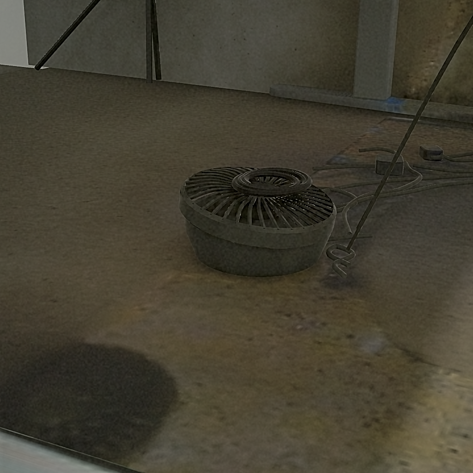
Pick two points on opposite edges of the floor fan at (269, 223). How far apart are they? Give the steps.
True size ≈ 19.1 cm
Opposite edges: (182, 214), (332, 231)
Size in pixels = sqrt((332 - 182)^2 + (231 - 214)^2) = 151 px
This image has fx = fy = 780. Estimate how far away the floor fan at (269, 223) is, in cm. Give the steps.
Depth = focal length * true size / size in pixels = 780 * 19.1 / 151 = 98.7 cm
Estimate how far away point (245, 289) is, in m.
0.94
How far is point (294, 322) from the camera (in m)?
0.87
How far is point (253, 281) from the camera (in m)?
0.96
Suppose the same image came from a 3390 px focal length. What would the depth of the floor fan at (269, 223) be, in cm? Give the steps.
Depth = focal length * true size / size in pixels = 3390 * 19.1 / 151 = 428.8 cm
